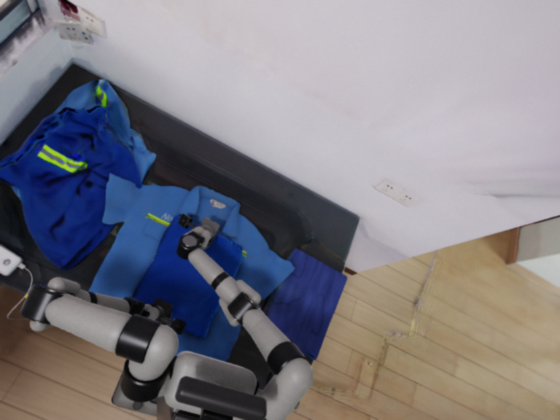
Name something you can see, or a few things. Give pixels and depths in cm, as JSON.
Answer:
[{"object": "white wall socket", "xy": [99, 28], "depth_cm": 125.1}]

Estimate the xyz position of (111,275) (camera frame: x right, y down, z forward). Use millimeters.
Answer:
(-601, 233, 1297)

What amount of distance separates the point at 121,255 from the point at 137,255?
0.179 ft

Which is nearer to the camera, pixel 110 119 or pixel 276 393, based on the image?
pixel 276 393

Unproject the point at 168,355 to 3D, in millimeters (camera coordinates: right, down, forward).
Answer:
(-229, 298, 744)

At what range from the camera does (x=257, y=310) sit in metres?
1.03

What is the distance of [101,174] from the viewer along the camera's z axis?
1349 millimetres

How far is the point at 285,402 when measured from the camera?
0.83 meters

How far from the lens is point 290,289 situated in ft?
4.86

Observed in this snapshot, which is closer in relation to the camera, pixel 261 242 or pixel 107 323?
pixel 107 323

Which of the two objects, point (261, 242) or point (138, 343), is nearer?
point (138, 343)

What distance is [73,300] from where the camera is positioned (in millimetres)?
772

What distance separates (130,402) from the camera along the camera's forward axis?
1.69 meters

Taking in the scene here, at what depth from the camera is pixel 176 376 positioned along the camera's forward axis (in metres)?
0.80

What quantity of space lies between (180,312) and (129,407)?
748 mm

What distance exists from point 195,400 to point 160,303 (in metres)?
0.60

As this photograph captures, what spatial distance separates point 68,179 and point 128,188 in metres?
0.20

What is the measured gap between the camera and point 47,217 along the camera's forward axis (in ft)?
4.13
